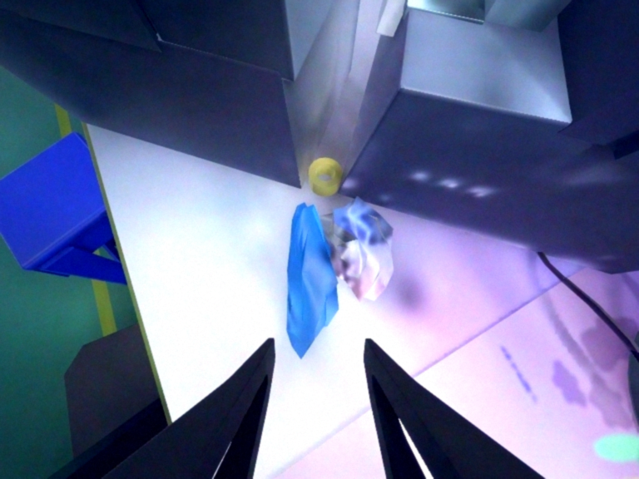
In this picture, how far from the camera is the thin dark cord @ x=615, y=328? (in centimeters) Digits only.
10.0

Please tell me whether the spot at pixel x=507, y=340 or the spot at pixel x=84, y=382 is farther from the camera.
spot at pixel x=84, y=382

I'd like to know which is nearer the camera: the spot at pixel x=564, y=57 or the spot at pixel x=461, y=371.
spot at pixel x=564, y=57

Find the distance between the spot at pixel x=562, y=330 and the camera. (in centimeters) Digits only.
12.5

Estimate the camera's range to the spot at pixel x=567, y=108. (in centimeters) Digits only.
6.2

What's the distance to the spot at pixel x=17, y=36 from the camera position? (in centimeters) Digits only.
8.5

